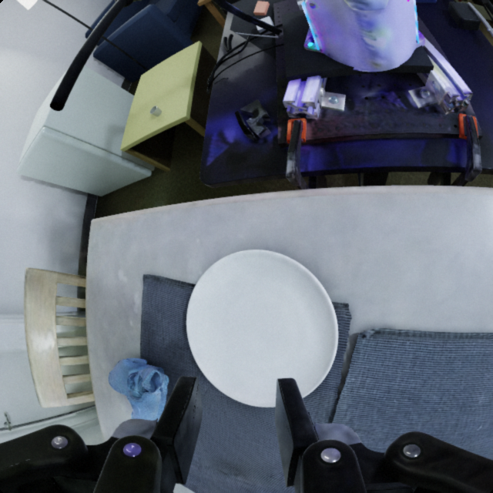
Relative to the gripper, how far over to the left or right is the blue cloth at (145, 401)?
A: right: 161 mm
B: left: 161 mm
B
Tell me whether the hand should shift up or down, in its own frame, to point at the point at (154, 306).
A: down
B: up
A
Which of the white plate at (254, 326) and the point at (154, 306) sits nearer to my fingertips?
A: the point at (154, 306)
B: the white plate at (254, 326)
B
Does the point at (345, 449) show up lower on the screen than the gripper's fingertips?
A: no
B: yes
B
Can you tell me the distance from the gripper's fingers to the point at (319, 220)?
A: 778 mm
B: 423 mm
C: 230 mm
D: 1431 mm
C
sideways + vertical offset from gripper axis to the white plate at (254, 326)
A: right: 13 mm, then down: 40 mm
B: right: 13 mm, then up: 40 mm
A
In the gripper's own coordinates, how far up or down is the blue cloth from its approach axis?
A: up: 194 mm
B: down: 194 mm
B
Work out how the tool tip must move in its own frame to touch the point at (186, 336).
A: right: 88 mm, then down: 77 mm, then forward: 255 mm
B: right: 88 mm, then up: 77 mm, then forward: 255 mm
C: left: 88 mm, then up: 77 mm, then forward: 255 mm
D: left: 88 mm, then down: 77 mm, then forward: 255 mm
D
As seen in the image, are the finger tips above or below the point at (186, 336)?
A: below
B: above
A
